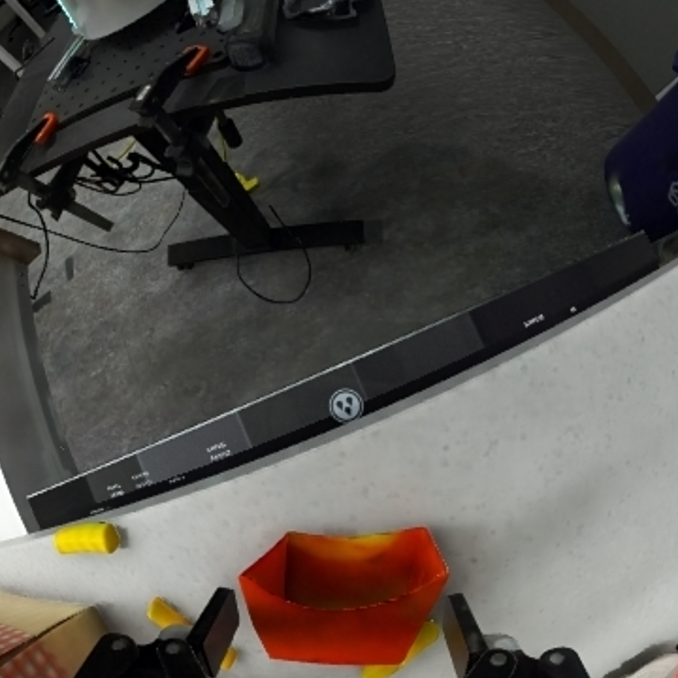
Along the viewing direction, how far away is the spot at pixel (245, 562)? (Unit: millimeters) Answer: roughly 136 mm
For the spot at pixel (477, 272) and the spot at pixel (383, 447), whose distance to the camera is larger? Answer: the spot at pixel (477, 272)
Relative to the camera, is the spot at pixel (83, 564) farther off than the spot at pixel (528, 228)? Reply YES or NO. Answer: NO
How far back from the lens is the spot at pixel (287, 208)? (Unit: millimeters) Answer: roughly 1047 mm
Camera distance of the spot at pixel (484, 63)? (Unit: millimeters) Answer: roughly 1055 mm
